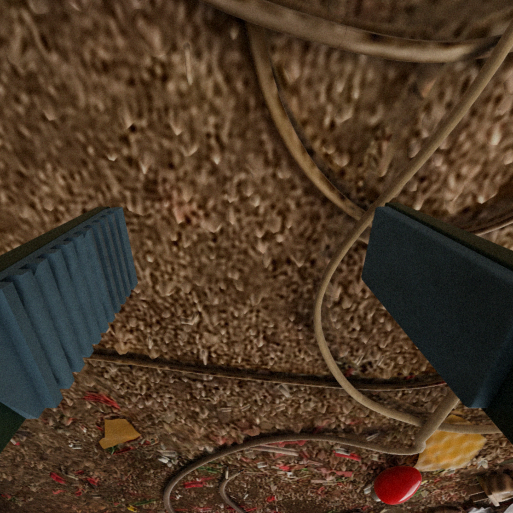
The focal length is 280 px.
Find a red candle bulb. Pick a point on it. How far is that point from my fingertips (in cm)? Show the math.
Where the fingertips would meet: at (247, 245), depth ≈ 8.2 cm
Red candle bulb: at (401, 479), depth ≈ 23.1 cm
Ahead = object depth - fingertip depth = 23.1 - 8.2 = 14.9 cm
Right of the fingertips ≈ 13.2 cm
Down from the fingertips ≈ 18.0 cm
Distance = √(ahead² + right² + down²) = √(14.9² + 13.2² + 18.0²) = 26.8 cm
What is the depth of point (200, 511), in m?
0.327
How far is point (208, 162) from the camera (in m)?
0.113
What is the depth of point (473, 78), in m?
0.096
